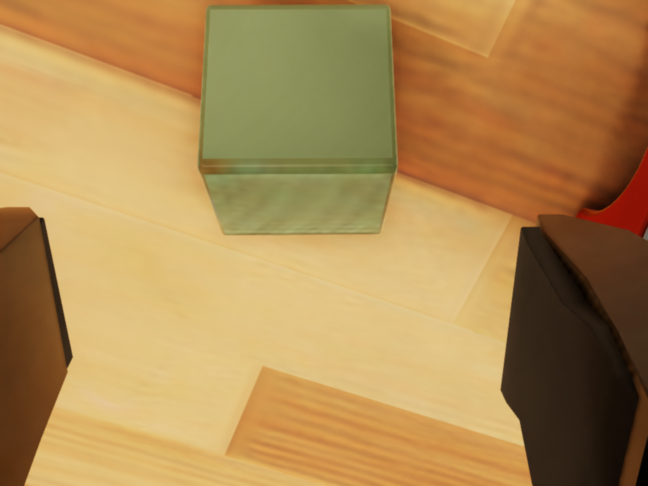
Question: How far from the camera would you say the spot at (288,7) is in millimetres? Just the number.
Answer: 113

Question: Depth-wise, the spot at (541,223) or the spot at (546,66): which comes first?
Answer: spot at (541,223)

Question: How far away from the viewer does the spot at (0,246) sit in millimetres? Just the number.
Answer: 67

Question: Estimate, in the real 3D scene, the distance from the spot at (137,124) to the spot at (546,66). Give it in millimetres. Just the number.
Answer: 87

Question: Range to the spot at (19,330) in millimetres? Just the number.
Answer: 70

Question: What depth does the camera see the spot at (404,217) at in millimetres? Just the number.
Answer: 164

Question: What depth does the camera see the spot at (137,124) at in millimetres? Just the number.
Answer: 154

